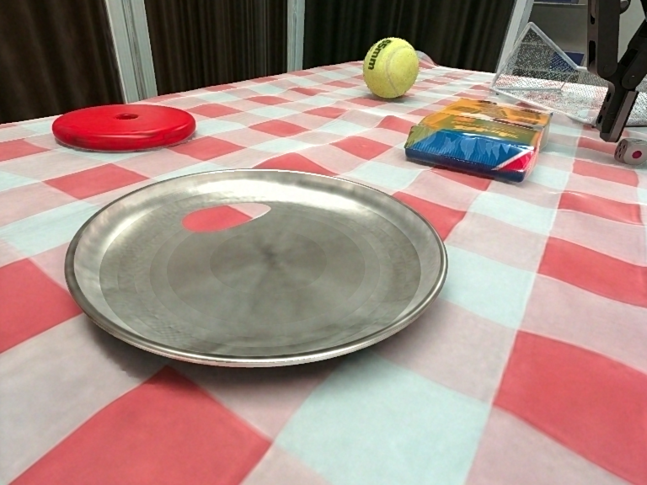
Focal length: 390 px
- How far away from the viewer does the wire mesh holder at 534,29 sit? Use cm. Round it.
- 53 cm.
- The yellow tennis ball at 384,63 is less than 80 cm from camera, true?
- Yep.
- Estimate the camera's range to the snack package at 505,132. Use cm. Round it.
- 27 cm.
